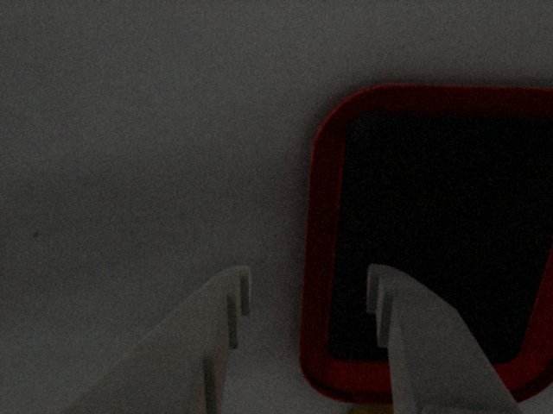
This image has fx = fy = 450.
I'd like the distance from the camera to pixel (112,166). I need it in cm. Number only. 13.4
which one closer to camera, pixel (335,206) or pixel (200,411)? pixel (200,411)
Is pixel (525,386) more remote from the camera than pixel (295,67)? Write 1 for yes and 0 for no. 1
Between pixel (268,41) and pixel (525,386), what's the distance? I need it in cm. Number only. 14.5
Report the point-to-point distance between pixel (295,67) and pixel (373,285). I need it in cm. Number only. 6.2
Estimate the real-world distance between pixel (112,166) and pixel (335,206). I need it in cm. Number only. 6.9
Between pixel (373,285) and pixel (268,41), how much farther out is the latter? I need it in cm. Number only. 2.0
